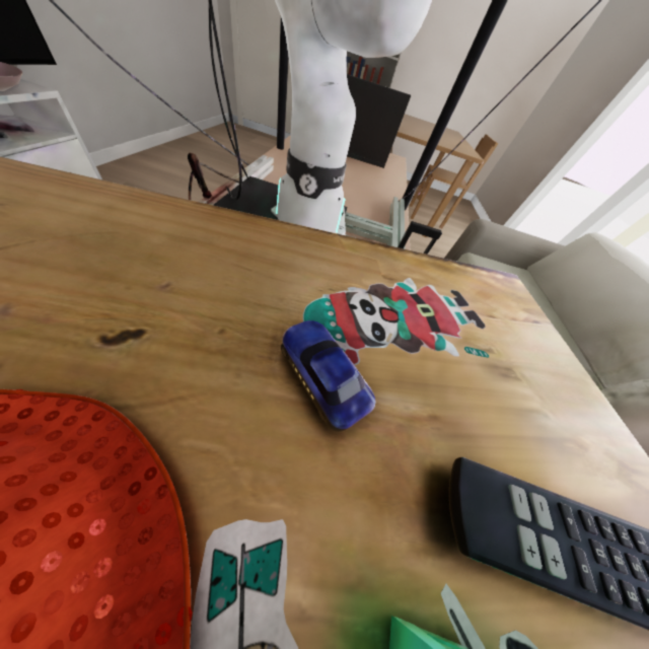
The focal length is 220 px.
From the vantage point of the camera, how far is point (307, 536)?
0.310 ft

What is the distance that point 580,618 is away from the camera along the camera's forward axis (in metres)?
0.097

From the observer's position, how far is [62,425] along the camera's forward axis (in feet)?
0.314

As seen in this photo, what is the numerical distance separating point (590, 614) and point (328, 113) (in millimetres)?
536

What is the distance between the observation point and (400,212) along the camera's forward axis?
0.735 metres

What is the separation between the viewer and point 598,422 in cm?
16.3

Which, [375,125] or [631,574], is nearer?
[631,574]

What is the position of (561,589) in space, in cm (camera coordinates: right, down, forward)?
(9.3, 10.4, 8.8)

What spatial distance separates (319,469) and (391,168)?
135.2cm

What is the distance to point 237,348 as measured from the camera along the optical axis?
5.51 inches

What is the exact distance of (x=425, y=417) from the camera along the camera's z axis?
0.452 ft

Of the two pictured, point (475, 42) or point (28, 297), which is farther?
point (475, 42)

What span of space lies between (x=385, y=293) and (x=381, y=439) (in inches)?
4.79

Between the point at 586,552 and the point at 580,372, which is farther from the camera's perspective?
the point at 580,372

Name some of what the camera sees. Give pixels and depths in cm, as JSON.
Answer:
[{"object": "black remote control", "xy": [487, 524], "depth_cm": 9.6}]

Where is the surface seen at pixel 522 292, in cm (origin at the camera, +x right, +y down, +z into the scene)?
(22.2, -3.6, 25.1)

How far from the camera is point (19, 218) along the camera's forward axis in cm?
16.7

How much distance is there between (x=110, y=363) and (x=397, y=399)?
16.3 centimetres
